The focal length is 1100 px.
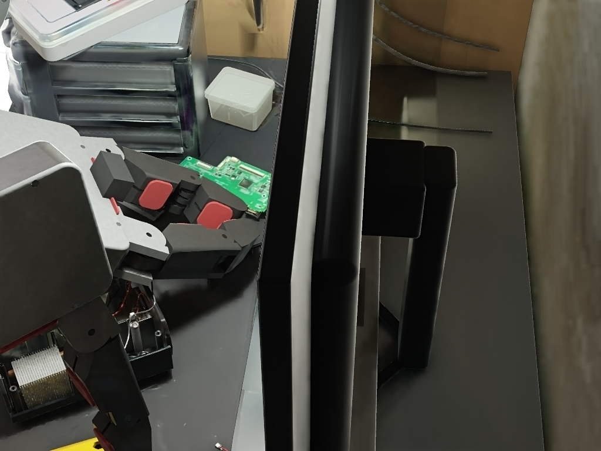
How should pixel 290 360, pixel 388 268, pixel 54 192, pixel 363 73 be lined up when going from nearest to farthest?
pixel 290 360 < pixel 54 192 < pixel 363 73 < pixel 388 268

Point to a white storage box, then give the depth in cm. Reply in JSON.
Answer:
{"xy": [68, 47], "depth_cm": 111.8}

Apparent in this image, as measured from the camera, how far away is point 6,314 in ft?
2.48

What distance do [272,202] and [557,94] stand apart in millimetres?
670

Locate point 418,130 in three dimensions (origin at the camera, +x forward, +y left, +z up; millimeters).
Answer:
(1296, -139, 112)

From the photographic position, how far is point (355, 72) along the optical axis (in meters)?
0.79

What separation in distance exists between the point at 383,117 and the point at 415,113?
0.04m

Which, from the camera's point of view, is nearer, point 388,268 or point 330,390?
point 330,390

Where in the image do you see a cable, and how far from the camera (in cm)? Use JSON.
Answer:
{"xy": [417, 63], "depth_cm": 135.7}

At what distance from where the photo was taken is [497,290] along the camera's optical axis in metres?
1.13

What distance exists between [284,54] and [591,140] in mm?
539

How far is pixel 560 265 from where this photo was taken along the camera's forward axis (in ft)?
3.40

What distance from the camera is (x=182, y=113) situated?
120.3 centimetres

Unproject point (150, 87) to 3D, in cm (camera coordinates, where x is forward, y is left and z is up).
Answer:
(118.3, 16.1, 14.8)

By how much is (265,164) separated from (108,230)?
326 millimetres

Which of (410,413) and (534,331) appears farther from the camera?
(534,331)

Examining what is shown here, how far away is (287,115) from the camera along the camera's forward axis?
1.778 feet

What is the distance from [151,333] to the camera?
1.05 metres

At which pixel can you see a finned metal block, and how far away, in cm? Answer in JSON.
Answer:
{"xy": [41, 369], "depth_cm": 99.1}

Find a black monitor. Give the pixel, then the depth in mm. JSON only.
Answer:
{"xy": [313, 283], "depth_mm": 671}

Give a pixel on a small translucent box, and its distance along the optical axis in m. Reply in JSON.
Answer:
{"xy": [250, 103], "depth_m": 1.254}

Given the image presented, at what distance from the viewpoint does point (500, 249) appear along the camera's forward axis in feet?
3.84
